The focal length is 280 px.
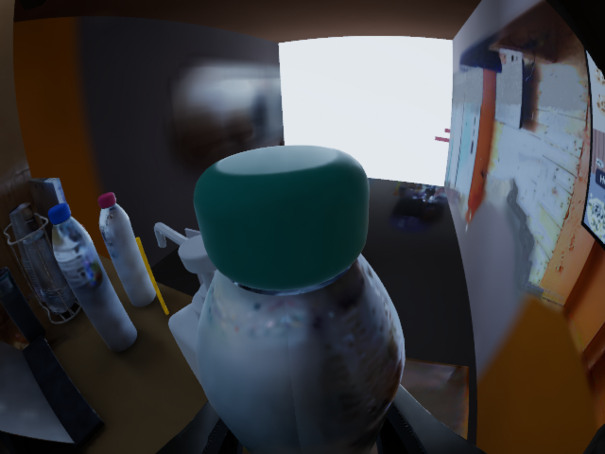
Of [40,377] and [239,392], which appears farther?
[40,377]

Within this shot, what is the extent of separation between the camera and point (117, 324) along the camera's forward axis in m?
0.29

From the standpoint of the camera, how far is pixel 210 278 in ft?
0.51

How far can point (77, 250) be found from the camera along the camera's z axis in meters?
0.24

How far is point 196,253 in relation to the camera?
0.460 feet

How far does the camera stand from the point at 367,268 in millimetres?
48

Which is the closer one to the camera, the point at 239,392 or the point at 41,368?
the point at 239,392

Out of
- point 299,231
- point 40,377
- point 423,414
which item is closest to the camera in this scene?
point 299,231

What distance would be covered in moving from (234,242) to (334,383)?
0.087ft

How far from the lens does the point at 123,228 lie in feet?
1.11

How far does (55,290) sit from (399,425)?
540 mm

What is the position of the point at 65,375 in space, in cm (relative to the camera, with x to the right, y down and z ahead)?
(-32.5, 20.5, 23.8)

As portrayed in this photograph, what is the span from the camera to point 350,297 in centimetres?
4.1

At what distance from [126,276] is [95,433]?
23.9cm

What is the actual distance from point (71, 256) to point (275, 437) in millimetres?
320

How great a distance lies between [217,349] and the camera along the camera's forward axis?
4.2cm

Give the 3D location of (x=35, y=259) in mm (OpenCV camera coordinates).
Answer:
(-438, 54, 297)
